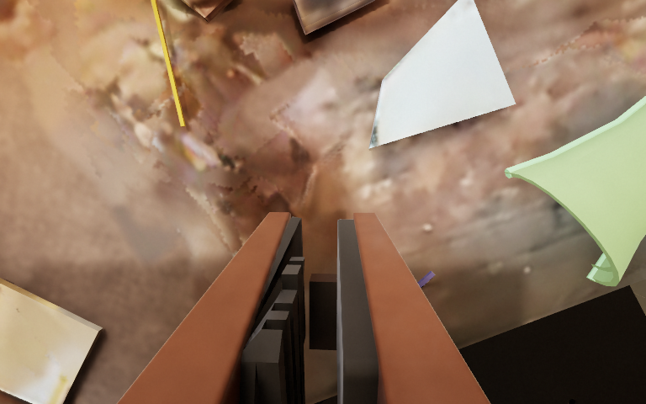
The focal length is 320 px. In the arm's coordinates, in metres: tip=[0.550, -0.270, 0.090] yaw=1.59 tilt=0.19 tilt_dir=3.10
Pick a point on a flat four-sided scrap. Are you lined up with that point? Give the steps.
Flat four-sided scrap: pixel (420, 92)
Spot straight below the gripper: (324, 238)
Error right in the image ≈ 0.027 m
Error up in the image ≈ 0.042 m
Image right, in the arm's axes = (cos(yaw), sin(yaw)) = (cos(1.59), sin(1.59)) = (-0.019, 1.000)
Image up, in the arm's axes = (-sin(yaw), cos(yaw)) = (-1.000, -0.019)
Move = error right * image right + error up * image up = 0.027 * (-0.019, 1.000) + 0.042 * (-1.000, -0.019) = (-0.043, 0.026) m
New position = tip + move = (0.550, -0.270) + (-0.043, 0.026) = (0.507, -0.244) m
Length of the move = sqrt((-0.043)^2 + 0.026^2) = 0.050 m
Lined up (within 0.02 m)? 0.050 >= 0.02, so no
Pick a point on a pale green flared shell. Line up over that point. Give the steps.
Pale green flared shell: pixel (617, 215)
Spot straight below the gripper: (324, 238)
Error right in the image ≈ 0.073 m
Error up in the image ≈ 0.011 m
Image right, in the arm's axes = (cos(yaw), sin(yaw)) = (cos(1.59), sin(1.59)) = (-0.019, 1.000)
Image up, in the arm's axes = (-sin(yaw), cos(yaw)) = (-1.000, -0.019)
Move = error right * image right + error up * image up = 0.073 * (-0.019, 1.000) + 0.011 * (-1.000, -0.019) = (-0.012, 0.073) m
New position = tip + move = (0.550, -0.270) + (-0.012, 0.073) = (0.538, -0.197) m
Length of the move = sqrt((-0.012)^2 + 0.073^2) = 0.074 m
Lined up before moving (within 0.02 m)? 0.074 >= 0.02, so no
